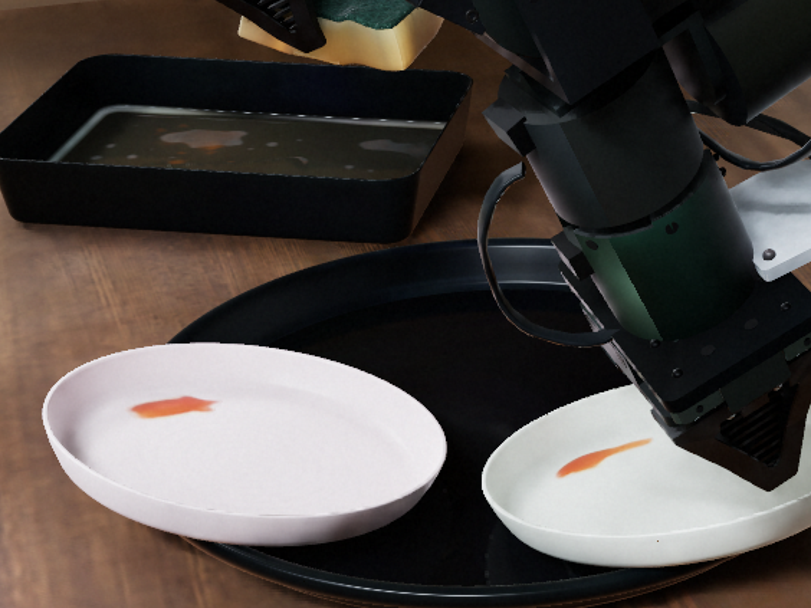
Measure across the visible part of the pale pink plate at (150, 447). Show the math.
Actual size ≈ 18.3 cm
Edge pixels: (44, 426), (444, 463)
Size in the image = √((444 − 44)² + (463 − 426)²) = 402 px
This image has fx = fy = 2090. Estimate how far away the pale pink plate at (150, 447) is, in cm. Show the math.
Depth = focal length × actual size ÷ size in the image = 2090 × 18.3 ÷ 402 = 95.1 cm
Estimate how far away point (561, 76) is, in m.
0.647
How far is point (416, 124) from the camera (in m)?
1.376
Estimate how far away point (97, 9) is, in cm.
160.2
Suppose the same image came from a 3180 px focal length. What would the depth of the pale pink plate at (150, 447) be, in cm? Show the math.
Depth = focal length × actual size ÷ size in the image = 3180 × 18.3 ÷ 402 = 144.8 cm
